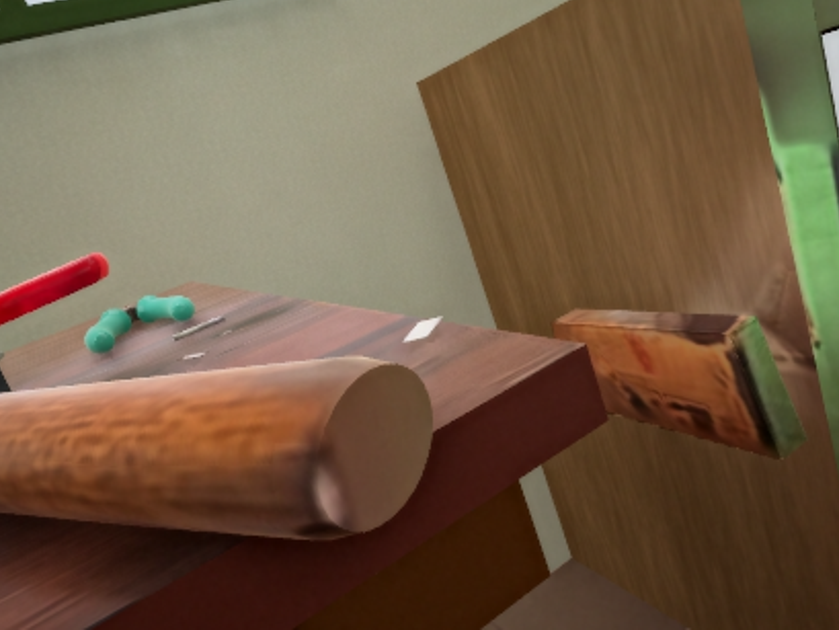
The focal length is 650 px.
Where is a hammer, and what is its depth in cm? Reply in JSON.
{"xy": [247, 454], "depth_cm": 9.4}
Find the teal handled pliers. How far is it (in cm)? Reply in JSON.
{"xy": [134, 312], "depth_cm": 46.6}
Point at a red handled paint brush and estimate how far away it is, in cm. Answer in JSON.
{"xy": [70, 280], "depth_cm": 26.3}
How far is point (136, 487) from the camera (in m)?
0.107
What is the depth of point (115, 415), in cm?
11.8
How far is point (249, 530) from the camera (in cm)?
9.9
